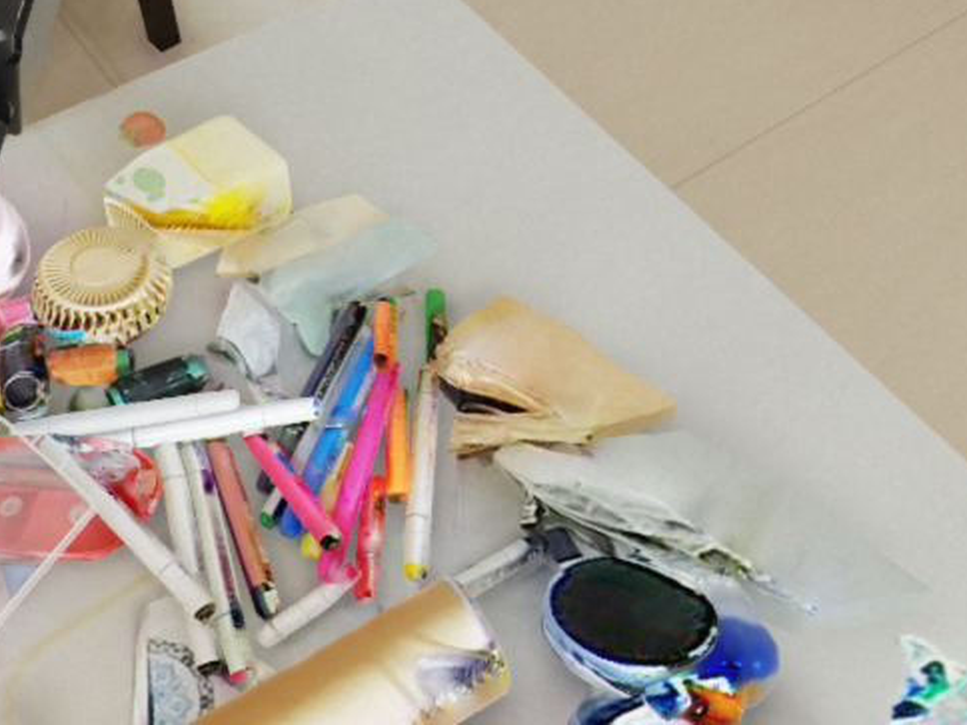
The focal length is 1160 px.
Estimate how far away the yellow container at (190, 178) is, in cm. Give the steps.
Physical size ≈ 7.8 cm
Edges: (171, 139), (223, 247)
Apparent size = √((223 - 171)² + (247 - 139)²) = 120 px
Distance from the camera = focal length × physical size / apparent size = 1160 × 7.8 / 120 = 75.4 cm
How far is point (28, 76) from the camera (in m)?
0.521
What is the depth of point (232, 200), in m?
0.752
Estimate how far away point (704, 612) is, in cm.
58.1
